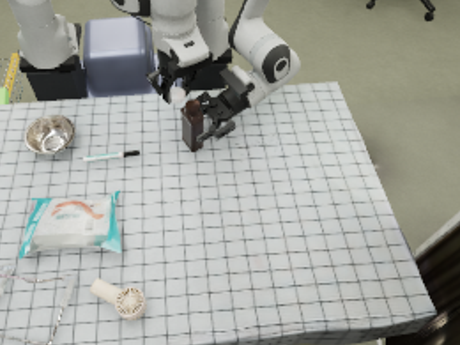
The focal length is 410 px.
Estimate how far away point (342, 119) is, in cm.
118.6
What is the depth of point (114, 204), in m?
1.000
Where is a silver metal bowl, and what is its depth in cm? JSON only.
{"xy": [45, 137], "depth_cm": 113.6}
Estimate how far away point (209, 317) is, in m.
0.862
